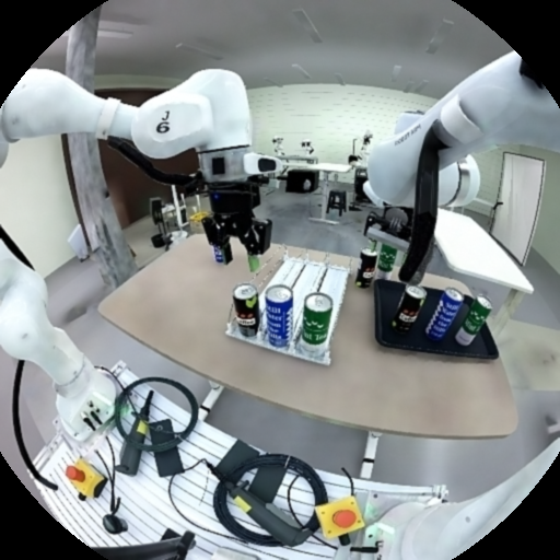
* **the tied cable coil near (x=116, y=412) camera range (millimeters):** 409
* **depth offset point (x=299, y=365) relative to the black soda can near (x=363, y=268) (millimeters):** -173
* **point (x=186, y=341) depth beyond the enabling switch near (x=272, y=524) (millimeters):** 255
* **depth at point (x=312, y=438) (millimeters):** 1023
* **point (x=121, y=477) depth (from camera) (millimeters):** 299
